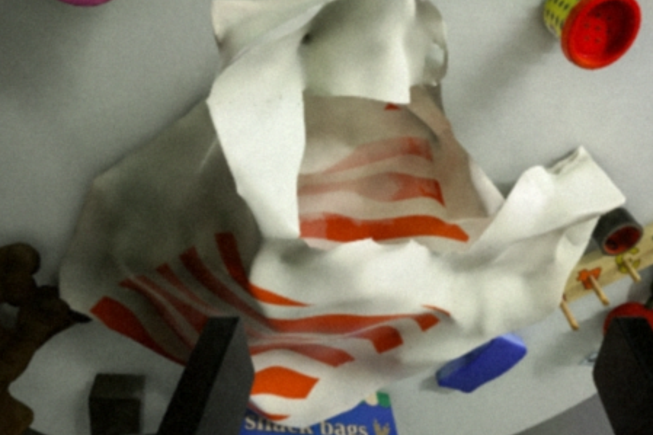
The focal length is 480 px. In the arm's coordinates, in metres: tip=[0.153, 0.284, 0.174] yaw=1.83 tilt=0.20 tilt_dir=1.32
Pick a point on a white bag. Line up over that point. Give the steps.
White bag: at (317, 146)
Spot straight below the gripper: (354, 58)
Offset right in the image ≈ -0.024 m
Offset up in the image ≈ -0.103 m
Image right, in the arm's axes = (cos(yaw), sin(yaw)) = (cos(1.83), sin(1.83)) = (-0.256, 0.967)
Image up, in the arm's axes = (-sin(yaw), cos(yaw)) = (-0.967, -0.256)
Move = offset right × image right + offset up × image up = -0.024 × (-0.256, 0.967) + (-0.103) × (-0.967, -0.256) = (0.106, 0.003) m
Target = tip + move = (0.153, 0.284) + (0.106, 0.003) = (0.259, 0.287) m
Distance to move = √(0.106² + 0.003²) = 0.106 m
Already lined up (within 0.02 m)? 0.106 ≥ 0.02, so no
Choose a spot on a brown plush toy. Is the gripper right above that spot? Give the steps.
Brown plush toy: at (6, 275)
Spot straight below the gripper: (354, 58)
Offset right in the image ≈ -0.266 m
Offset up in the image ≈ -0.169 m
Image right, in the arm's axes = (cos(yaw), sin(yaw)) = (cos(1.83), sin(1.83)) = (-0.256, 0.967)
Image up, in the arm's axes = (-sin(yaw), cos(yaw)) = (-0.967, -0.256)
Move = offset right × image right + offset up × image up = -0.266 × (-0.256, 0.967) + (-0.169) × (-0.967, -0.256) = (0.232, -0.214) m
Target = tip + move = (0.153, 0.284) + (0.232, -0.214) = (0.385, 0.070) m
Distance to move = √(0.232² + (-0.214)²) = 0.316 m
Lined up (within 0.02 m)? 0.316 ≥ 0.02, so no
